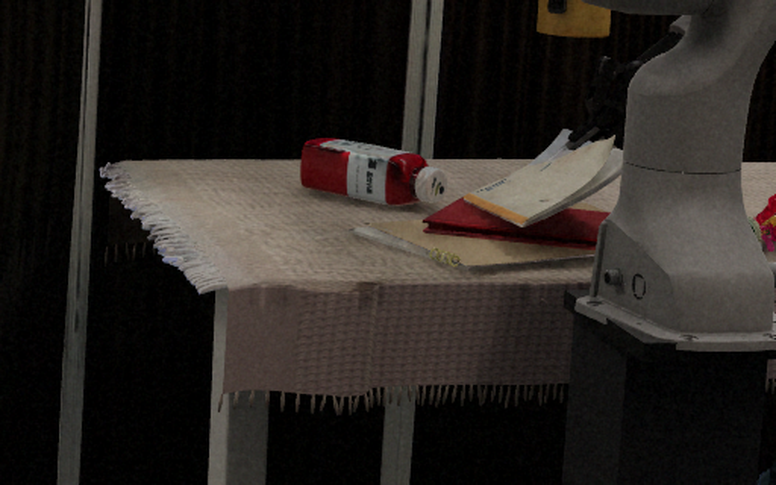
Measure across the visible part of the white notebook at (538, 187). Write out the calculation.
Real size ≈ 15.0 cm
Edges: (497, 216), (615, 136)
Size in pixels = √((615 − 497)² + (216 − 136)²) = 143 px
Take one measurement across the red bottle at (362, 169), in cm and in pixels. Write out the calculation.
Real size ≈ 6.6 cm
Edges: (356, 198), (368, 144)
Size in pixels = √((368 − 356)² + (198 − 144)²) = 55 px
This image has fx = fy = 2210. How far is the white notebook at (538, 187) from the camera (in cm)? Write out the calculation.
Distance from the camera = focal length × real size ÷ size in pixels = 2210 × 15.0 ÷ 143 = 231.8 cm
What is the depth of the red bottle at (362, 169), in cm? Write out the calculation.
Distance from the camera = focal length × real size ÷ size in pixels = 2210 × 6.6 ÷ 55 = 265.2 cm
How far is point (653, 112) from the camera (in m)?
2.001
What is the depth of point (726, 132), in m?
2.002
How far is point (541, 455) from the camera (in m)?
3.386
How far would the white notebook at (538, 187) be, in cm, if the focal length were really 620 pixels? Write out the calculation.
Distance from the camera = focal length × real size ÷ size in pixels = 620 × 15.0 ÷ 143 = 65.0 cm
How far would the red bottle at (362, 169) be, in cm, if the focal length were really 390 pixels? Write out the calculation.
Distance from the camera = focal length × real size ÷ size in pixels = 390 × 6.6 ÷ 55 = 46.8 cm
